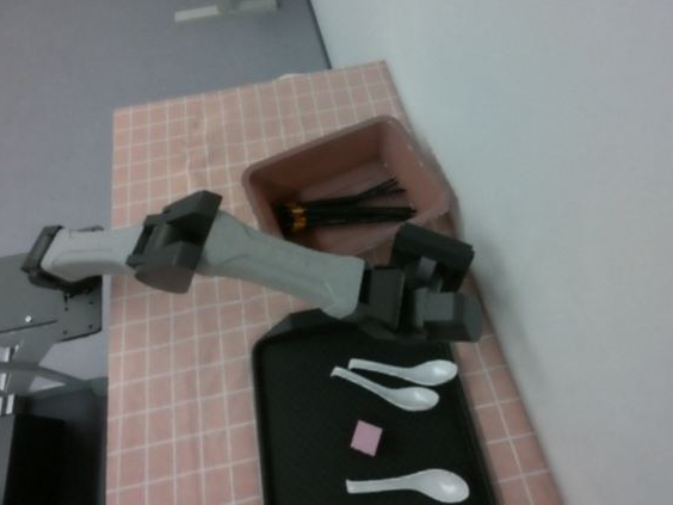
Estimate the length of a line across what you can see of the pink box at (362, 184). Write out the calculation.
Actual size: about 30.3 cm
Opposite edges: (259, 227), (427, 159)
Size in pixels = sqrt((427 - 259)^2 + (227 - 159)^2) = 181 px
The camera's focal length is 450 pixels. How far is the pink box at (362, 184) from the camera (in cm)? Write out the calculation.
Distance from the camera = focal length * actual size / size in pixels = 450 * 30.3 / 181 = 75.3 cm
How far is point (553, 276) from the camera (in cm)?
49.4
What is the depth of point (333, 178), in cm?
85.9
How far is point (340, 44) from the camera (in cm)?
157.1
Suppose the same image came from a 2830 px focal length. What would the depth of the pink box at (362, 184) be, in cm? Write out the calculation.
Distance from the camera = focal length * actual size / size in pixels = 2830 * 30.3 / 181 = 473.8 cm
